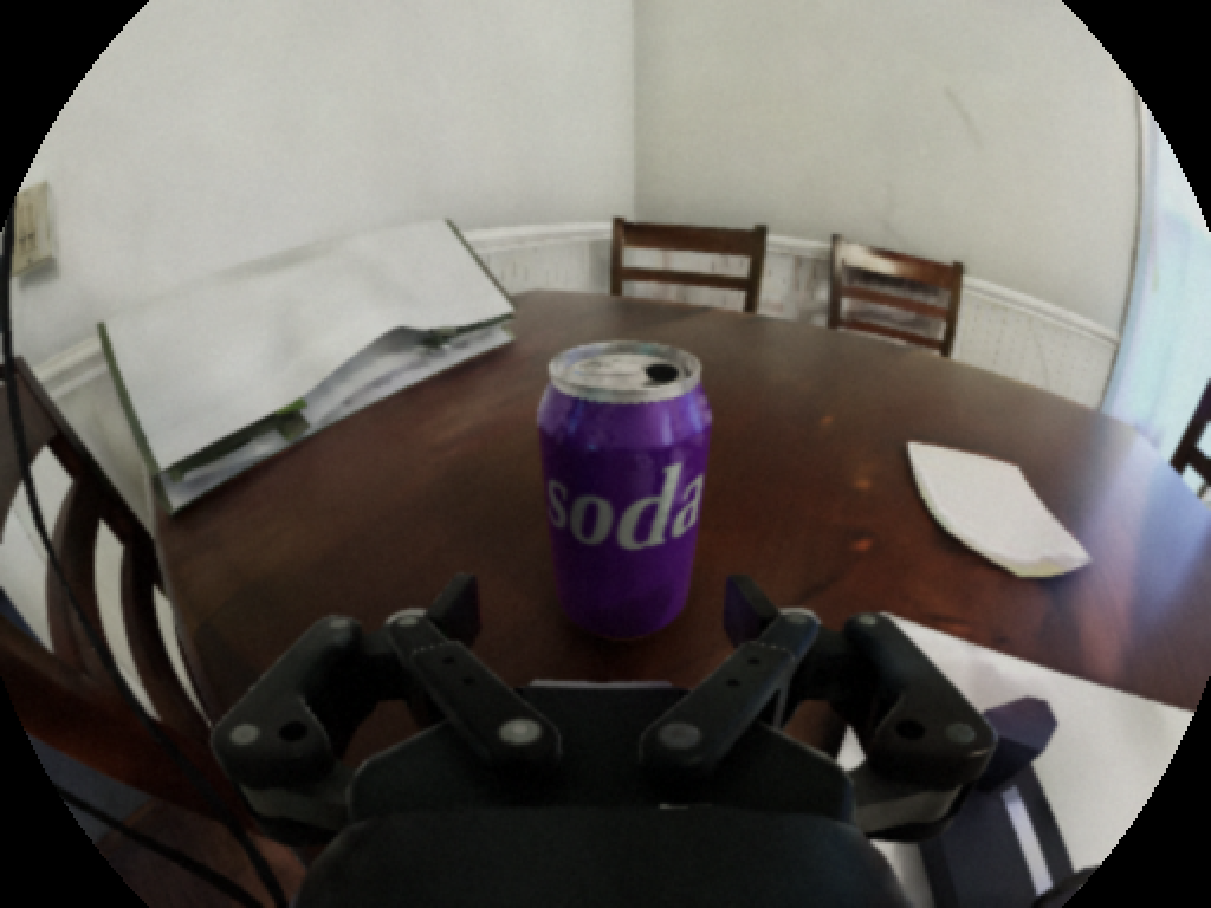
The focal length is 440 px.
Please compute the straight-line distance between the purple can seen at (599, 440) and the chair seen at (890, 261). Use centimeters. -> 133.9cm
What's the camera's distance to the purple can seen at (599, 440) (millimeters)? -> 138mm
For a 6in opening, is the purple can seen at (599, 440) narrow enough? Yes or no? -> yes
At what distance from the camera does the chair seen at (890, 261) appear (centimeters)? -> 102.5cm
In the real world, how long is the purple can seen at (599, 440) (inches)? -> 5.1in
